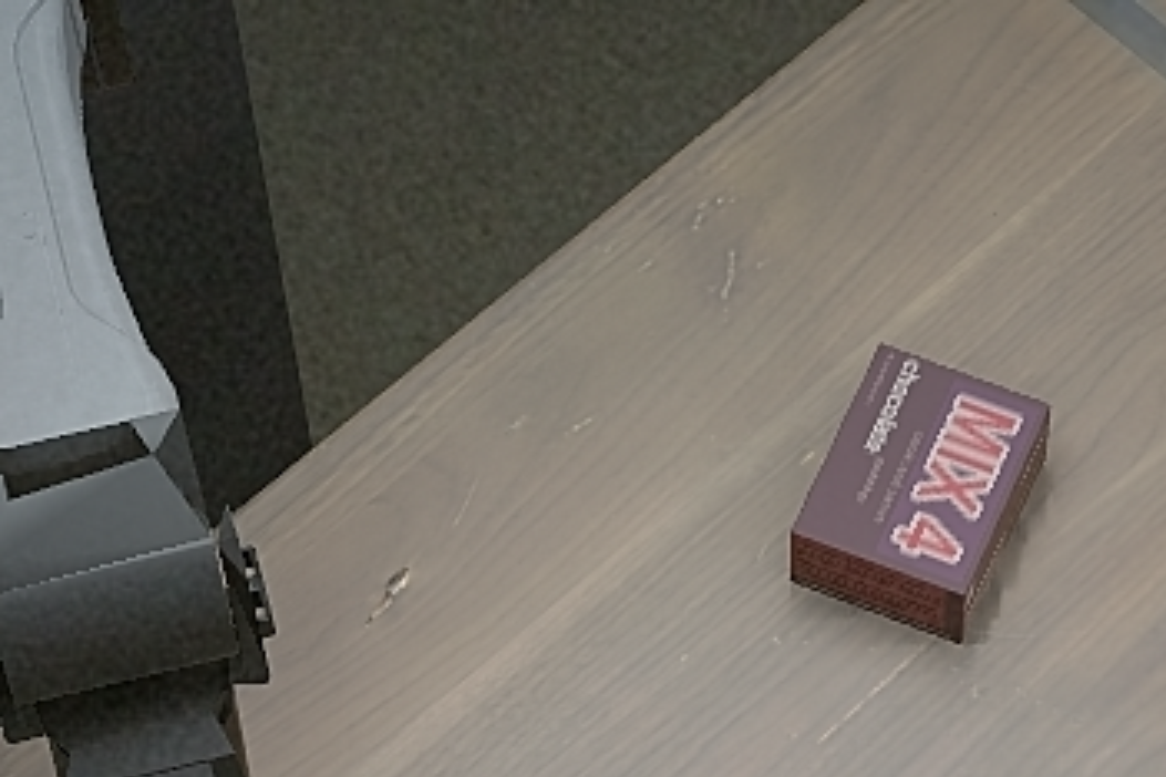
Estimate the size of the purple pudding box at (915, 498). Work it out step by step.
Actual size: about 9.3 cm
Edges: (865, 610), (972, 375)
Apparent size = sqrt((972 - 865)^2 + (610 - 375)^2) = 258 px
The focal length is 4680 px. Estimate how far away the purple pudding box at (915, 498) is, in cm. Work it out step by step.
Distance = focal length * actual size / apparent size = 4680 * 9.3 / 258 = 168.7 cm
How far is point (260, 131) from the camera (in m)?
2.798
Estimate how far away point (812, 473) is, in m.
1.709
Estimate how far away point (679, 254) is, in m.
1.748
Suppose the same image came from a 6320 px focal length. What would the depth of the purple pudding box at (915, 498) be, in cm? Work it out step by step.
Distance = focal length * actual size / apparent size = 6320 * 9.3 / 258 = 227.8 cm
